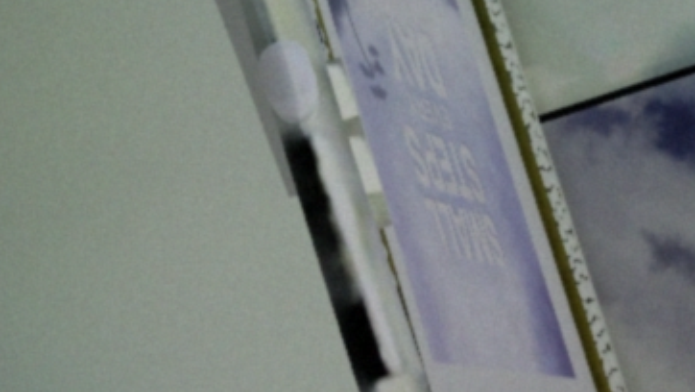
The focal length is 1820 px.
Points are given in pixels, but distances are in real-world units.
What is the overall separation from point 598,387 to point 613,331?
0.045 metres

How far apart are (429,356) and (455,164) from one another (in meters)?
0.131

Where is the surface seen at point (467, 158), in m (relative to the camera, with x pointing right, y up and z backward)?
(0.056, 0.017, -0.848)

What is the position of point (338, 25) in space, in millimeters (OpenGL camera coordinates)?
(-4, 73, -779)

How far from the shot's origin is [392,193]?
0.760m

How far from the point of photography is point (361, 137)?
1.774ft

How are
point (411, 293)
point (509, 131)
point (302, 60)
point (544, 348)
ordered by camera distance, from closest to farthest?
point (302, 60) < point (411, 293) < point (544, 348) < point (509, 131)

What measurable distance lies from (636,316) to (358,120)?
400 millimetres

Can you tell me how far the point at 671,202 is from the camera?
0.928 metres

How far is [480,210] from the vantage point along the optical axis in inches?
32.99

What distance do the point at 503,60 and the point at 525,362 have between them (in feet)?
0.601

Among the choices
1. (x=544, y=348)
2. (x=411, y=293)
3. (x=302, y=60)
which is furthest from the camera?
(x=544, y=348)

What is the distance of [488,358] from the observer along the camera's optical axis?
78.0cm

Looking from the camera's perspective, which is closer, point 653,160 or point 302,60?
point 302,60

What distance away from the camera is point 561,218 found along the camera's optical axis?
0.913m

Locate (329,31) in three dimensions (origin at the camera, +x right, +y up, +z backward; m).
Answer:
(-0.008, 0.069, -0.768)

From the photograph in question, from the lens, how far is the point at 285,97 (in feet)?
1.634

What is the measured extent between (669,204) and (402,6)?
18.4 centimetres

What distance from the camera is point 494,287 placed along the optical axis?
816mm

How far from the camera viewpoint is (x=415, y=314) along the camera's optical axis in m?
0.734

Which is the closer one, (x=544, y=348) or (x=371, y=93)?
(x=371, y=93)

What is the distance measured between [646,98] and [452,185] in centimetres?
17.2

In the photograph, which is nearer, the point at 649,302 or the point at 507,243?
the point at 507,243
